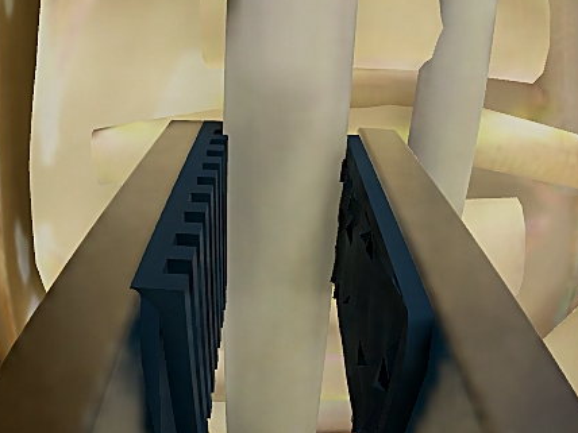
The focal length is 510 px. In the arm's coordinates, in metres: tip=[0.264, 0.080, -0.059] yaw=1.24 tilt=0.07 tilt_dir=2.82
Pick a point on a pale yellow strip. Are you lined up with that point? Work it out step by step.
Pale yellow strip: pixel (508, 146)
Spot straight below the gripper: (280, 134)
Error right in the image ≈ 0.055 m
Error up in the image ≈ 0.000 m
Image right, in the arm's axes = (cos(yaw), sin(yaw)) = (cos(1.24), sin(1.24)) = (0.325, 0.946)
Image up, in the arm's axes = (-sin(yaw), cos(yaw)) = (-0.946, 0.325)
Move = error right × image right + error up × image up = 0.055 × (0.325, 0.946) + 0.000 × (-0.946, 0.325) = (0.018, 0.052) m
Goal = tip + move = (0.264, 0.080) + (0.018, 0.052) = (0.282, 0.132) m
Length of the move = √(0.018² + 0.052²) = 0.055 m
Lined up (within 0.02 m)? 0.055 ≥ 0.02, so no
